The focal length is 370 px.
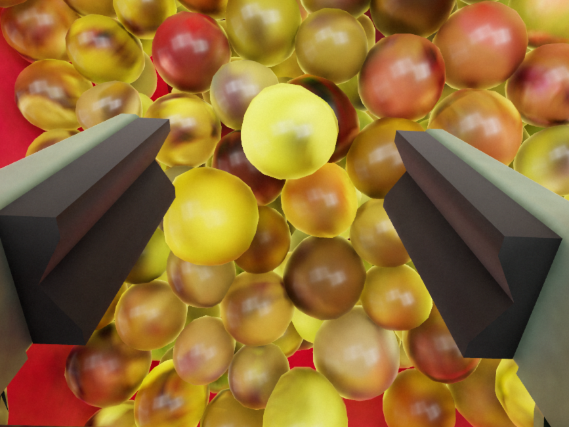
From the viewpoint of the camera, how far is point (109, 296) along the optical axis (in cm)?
6.3

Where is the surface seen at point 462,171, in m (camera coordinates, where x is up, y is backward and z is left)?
(0.008, -0.067, -0.032)

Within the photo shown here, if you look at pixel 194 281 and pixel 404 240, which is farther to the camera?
pixel 194 281

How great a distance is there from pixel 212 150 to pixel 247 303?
7.1cm

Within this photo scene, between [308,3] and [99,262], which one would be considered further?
[308,3]

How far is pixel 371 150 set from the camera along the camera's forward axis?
149 millimetres

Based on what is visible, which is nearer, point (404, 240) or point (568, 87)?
point (404, 240)

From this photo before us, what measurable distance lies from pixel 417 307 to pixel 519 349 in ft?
0.332

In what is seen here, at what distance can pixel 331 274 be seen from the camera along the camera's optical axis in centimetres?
15.5

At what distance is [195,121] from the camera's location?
6.12 inches

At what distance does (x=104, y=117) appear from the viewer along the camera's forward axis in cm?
15.7

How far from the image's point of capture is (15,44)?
163 millimetres

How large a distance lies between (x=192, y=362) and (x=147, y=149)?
0.382 ft

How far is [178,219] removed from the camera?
127 millimetres

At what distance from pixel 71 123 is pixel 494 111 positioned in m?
0.185

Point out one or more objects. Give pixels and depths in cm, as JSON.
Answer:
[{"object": "jujube", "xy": [289, 117], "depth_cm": 11.7}]

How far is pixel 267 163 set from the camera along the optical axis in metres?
0.124

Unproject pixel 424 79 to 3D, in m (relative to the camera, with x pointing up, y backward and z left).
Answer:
(0.054, -0.143, -0.056)
